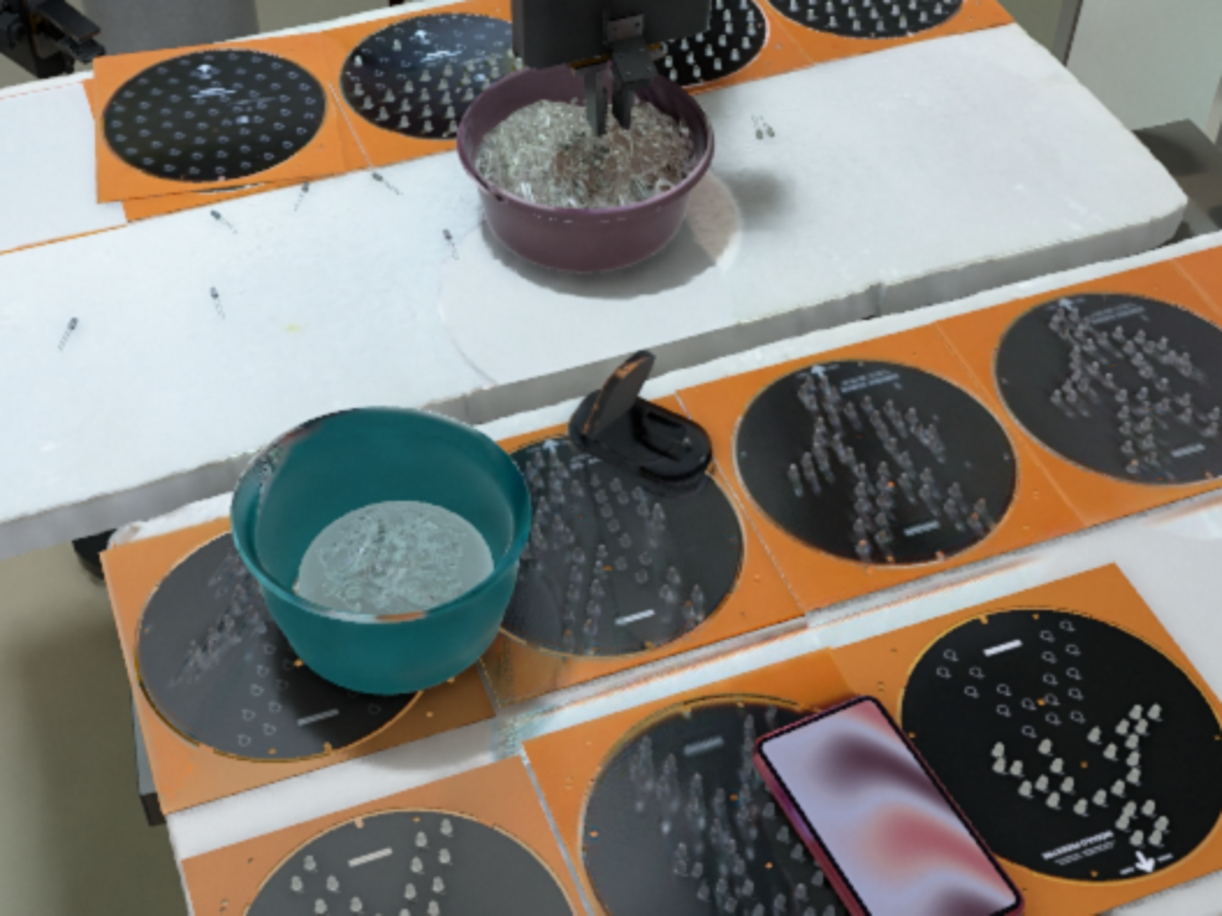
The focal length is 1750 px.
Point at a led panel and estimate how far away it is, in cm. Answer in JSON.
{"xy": [1137, 439], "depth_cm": 118.2}
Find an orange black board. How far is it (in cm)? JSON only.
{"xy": [228, 112], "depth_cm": 148.5}
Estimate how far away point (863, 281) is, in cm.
133.1
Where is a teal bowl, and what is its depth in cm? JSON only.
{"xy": [309, 471], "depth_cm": 109.1}
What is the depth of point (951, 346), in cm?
124.6
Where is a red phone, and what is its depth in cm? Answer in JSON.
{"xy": [831, 778], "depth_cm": 98.1}
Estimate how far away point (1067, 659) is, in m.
1.06
